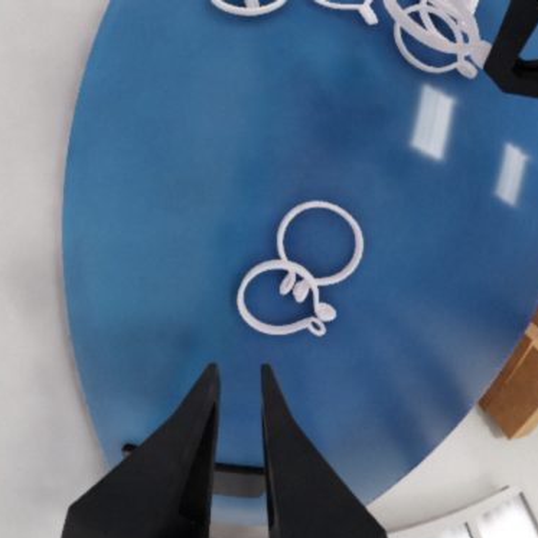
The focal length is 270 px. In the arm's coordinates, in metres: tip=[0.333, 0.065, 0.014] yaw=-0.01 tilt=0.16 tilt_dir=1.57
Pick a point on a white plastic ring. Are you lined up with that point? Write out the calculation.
White plastic ring: at (434, 42)
Spot straight below the gripper: (246, 303)
Offset right in the image ~ 0.070 m
Offset up in the image ~ 0.130 m
Image right, in the arm's axes = (cos(yaw), sin(yaw)) = (cos(-0.01), sin(-0.01)) = (1.000, -0.010)
Image up, in the arm's axes = (-sin(yaw), cos(yaw)) = (0.010, 1.000)
Move = offset right * image right + offset up * image up = 0.070 * (1.000, -0.010) + 0.130 * (0.010, 1.000) = (0.071, 0.129) m
Goal = tip + move = (0.333, 0.065) + (0.071, 0.129) = (0.404, 0.194) m
Length of the move = sqrt(0.071**2 + 0.129**2) = 0.147 m
Lined up (within 0.02 m)? 0.147 >= 0.02, so no
